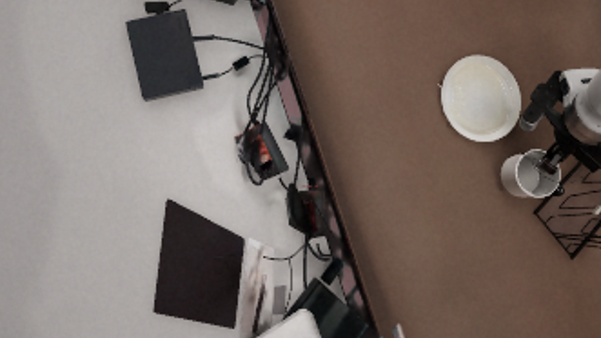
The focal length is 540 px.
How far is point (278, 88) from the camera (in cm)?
104.1
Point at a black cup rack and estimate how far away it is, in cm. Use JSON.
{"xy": [581, 218], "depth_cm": 117.9}
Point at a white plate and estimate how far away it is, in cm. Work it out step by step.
Location: (471, 102)
Edges: (481, 56), (481, 141)
Size in the image = 141 − 56 = 85 px
Physical size ≈ 18.3 cm
Depth = focal length × physical size / size in the image = 540 × 18.3 / 85 = 116.3 cm
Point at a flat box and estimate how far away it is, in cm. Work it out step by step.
Location: (178, 66)
Edges: (155, 14), (174, 96)
Size in the image = √((174 − 155)² + (96 − 14)²) = 84 px
Physical size ≈ 15.2 cm
Depth = focal length × physical size / size in the image = 540 × 15.2 / 84 = 97.7 cm
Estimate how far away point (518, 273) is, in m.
1.122
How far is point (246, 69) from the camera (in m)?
1.041
